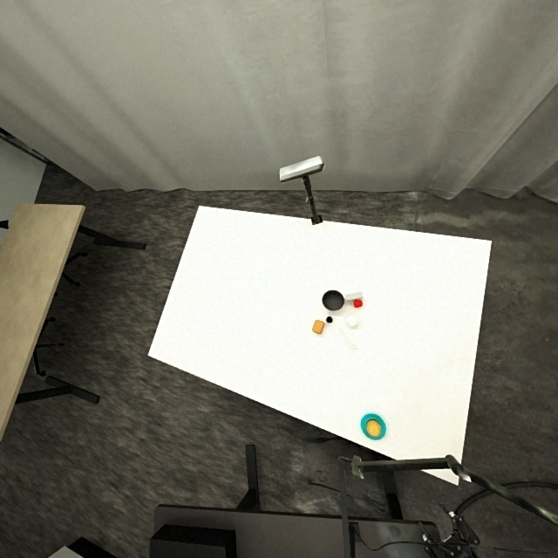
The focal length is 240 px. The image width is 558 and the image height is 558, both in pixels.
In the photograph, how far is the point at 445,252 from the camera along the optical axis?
1.030 m

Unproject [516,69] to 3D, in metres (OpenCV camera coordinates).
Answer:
(0.975, -0.860, 0.984)

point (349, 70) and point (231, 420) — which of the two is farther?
point (231, 420)

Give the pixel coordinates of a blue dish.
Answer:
(365, 432)

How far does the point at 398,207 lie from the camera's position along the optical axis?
6.347 ft

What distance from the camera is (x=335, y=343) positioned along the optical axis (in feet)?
3.540

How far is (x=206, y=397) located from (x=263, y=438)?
589mm

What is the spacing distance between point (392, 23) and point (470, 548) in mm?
1793

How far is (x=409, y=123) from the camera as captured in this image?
4.355 feet

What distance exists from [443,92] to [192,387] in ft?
8.496

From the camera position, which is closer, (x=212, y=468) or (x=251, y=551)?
(x=251, y=551)

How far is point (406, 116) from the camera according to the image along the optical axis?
4.236 feet

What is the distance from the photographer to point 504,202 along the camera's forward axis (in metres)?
1.720

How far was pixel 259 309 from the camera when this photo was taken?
1224 mm

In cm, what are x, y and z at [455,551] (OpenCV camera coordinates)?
(50.6, 78.1, 68.7)

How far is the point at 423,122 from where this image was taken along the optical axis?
1308 millimetres

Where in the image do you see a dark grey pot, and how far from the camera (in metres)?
(330, 299), 1.125 metres

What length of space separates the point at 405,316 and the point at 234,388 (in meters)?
0.853

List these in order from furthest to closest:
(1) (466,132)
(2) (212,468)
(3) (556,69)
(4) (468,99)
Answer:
(2) (212,468) > (1) (466,132) > (4) (468,99) > (3) (556,69)
